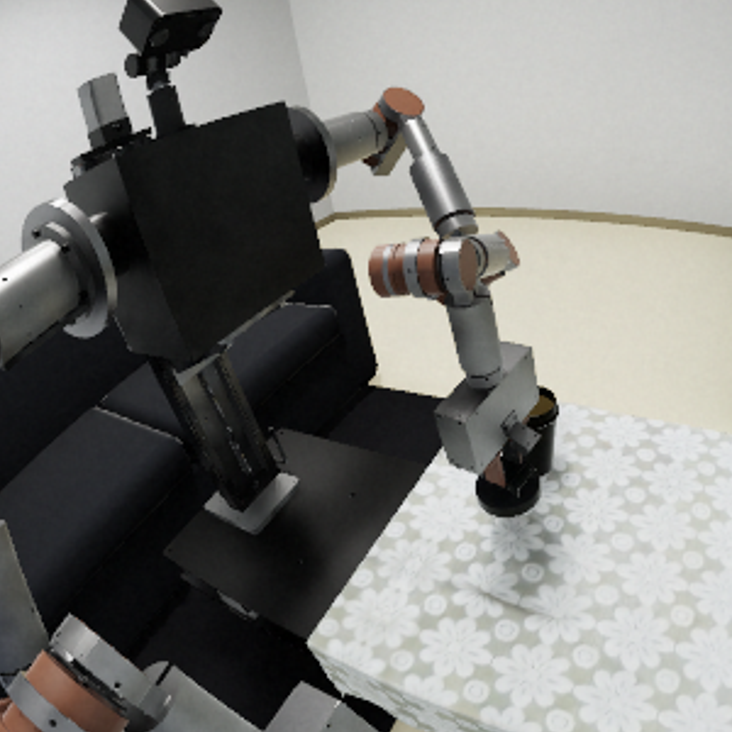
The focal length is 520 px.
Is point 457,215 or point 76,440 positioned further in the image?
point 76,440

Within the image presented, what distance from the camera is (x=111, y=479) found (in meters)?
1.269

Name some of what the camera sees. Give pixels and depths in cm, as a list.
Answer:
- black lid (523,477): 62.6 cm

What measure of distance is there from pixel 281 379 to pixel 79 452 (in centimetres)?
69.9

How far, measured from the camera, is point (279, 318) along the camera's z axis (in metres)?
1.846

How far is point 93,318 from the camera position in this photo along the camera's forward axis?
22.23 inches

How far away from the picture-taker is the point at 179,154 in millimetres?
581

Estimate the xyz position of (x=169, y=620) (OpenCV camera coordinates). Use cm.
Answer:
(-62.7, 73.3, 136.0)

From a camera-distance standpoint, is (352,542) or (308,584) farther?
(352,542)

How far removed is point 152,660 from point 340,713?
129.5 centimetres

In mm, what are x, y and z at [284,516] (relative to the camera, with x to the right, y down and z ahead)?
(-186, 321, 1092)

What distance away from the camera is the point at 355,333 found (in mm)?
1955

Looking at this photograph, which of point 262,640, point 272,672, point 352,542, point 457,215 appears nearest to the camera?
point 457,215

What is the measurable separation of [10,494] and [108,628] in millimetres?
554

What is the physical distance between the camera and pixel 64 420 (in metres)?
1.626

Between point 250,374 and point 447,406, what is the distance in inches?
43.72

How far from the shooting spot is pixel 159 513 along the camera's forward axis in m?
1.346

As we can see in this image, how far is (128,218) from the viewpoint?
1.838 feet
